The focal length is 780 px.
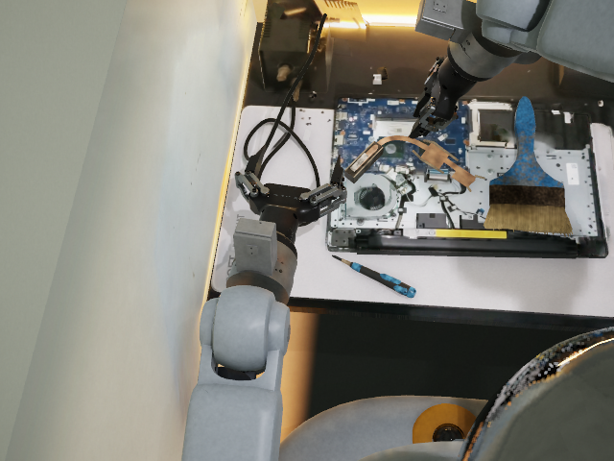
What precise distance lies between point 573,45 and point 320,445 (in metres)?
0.61

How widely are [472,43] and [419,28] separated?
0.06 metres

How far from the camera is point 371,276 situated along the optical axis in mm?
1063

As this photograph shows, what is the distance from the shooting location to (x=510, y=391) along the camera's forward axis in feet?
0.76

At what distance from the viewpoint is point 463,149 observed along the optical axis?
1.13 meters

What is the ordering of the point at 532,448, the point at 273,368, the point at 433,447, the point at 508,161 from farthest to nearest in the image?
the point at 508,161
the point at 273,368
the point at 433,447
the point at 532,448

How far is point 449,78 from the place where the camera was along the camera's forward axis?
959 millimetres

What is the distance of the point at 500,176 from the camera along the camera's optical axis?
110.4cm

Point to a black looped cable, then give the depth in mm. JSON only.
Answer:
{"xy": [298, 139], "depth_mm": 1159}

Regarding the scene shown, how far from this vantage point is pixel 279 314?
33.18 inches

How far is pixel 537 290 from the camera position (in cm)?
104.5

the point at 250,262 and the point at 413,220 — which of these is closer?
the point at 250,262

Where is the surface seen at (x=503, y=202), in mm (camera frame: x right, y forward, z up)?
(274, 1084, 39)

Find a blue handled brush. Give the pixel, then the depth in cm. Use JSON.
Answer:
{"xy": [526, 180], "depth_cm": 109.5}

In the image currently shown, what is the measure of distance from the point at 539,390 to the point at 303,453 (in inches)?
34.79

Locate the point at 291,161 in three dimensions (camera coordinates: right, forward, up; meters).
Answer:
(-0.024, 1.161, 0.102)

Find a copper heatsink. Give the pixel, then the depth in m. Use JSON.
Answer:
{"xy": [376, 149], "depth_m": 1.122}

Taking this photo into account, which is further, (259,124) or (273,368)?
(259,124)

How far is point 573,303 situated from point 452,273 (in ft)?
0.53

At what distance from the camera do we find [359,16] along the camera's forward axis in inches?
45.09
